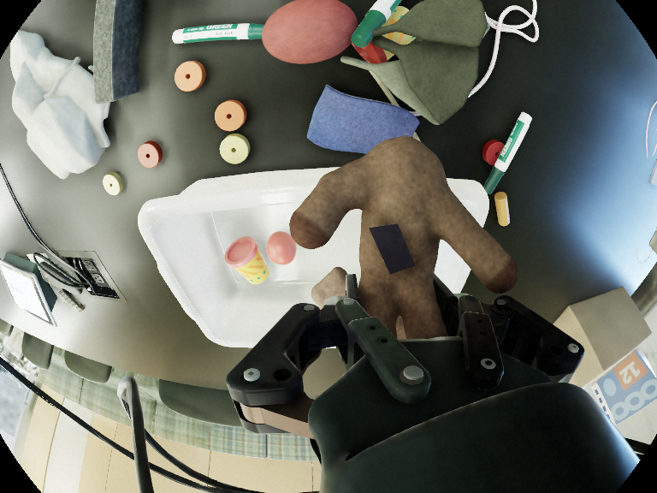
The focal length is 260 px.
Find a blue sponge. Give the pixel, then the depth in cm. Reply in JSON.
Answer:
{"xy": [368, 128], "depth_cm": 25.2}

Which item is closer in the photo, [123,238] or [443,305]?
[443,305]

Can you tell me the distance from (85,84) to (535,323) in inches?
17.84

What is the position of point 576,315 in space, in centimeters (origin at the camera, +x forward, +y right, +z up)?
(54.5, 79.3, -22.1)

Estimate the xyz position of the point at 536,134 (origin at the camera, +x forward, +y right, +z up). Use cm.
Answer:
(26.3, 29.6, 15.9)

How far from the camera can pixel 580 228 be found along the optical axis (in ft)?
1.230

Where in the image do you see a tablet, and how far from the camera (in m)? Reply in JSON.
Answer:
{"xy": [44, 316], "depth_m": 0.414}

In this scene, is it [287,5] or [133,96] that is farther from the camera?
[133,96]

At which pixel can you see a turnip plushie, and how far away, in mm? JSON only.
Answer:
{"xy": [424, 74], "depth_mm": 172}

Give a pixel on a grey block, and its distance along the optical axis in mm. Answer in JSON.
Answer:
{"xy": [111, 46], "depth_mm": 137}

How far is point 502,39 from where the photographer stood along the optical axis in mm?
188

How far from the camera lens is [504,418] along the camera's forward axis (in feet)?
0.091

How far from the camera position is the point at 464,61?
157 millimetres

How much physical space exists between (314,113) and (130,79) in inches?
8.68

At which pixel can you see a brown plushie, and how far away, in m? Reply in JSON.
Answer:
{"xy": [389, 176], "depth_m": 0.124}

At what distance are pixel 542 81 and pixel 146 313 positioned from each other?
33.71 inches

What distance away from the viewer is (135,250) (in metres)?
0.374

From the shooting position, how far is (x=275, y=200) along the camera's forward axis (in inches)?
8.37

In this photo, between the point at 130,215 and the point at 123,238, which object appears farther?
the point at 123,238

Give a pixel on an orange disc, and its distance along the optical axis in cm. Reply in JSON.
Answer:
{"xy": [223, 120], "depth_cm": 24.7}

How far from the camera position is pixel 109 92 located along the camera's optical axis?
0.167 meters

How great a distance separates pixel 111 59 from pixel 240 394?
1.018 feet

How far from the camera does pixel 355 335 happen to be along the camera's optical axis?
0.093 meters
